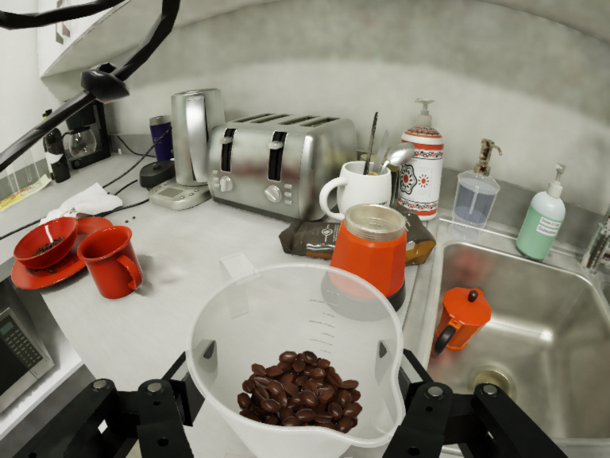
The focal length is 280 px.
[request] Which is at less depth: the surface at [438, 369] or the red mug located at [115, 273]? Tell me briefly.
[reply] Pretty sure it's the red mug located at [115, 273].
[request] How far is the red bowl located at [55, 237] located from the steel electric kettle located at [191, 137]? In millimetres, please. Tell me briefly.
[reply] About 373mm, straight-line.
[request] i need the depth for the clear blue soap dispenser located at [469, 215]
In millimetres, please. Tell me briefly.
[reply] Somewhere near 432mm.
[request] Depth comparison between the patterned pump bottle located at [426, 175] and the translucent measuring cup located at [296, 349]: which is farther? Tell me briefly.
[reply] That would be the patterned pump bottle.
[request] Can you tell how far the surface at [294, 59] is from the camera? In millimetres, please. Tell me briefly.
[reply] Maybe 604mm.
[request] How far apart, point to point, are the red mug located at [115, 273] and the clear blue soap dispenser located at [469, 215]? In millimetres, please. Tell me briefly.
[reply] Roughly 569mm in a straight line.
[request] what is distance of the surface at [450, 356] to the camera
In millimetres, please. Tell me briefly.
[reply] The surface at [450, 356] sits about 441mm away.
